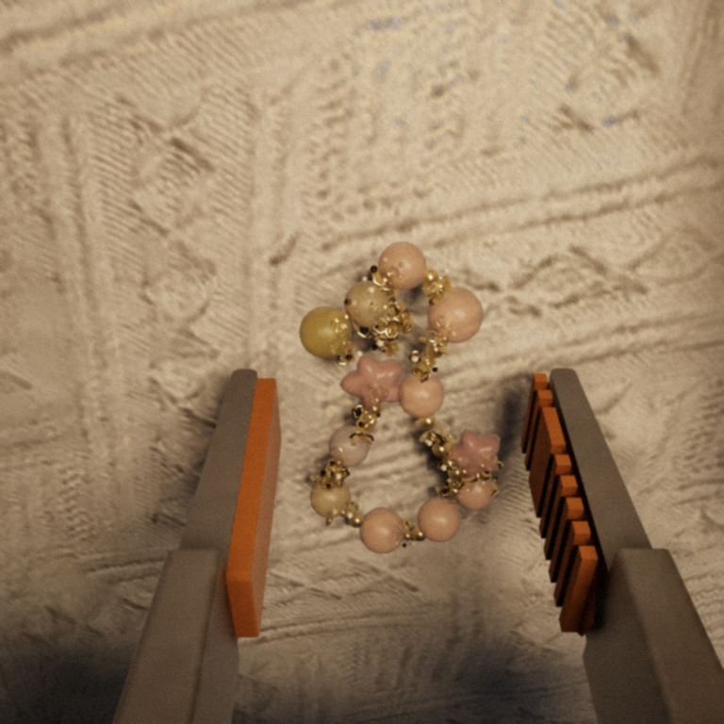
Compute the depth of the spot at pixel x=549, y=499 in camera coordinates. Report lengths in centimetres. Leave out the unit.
11.6
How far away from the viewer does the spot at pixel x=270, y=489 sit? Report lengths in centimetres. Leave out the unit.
11.9
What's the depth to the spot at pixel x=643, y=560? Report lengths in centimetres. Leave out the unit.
9.3
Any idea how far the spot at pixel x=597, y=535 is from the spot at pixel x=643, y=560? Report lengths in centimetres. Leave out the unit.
1.0
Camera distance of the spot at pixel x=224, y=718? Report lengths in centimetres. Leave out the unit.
9.7
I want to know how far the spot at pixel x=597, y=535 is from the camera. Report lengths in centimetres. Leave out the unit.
10.2
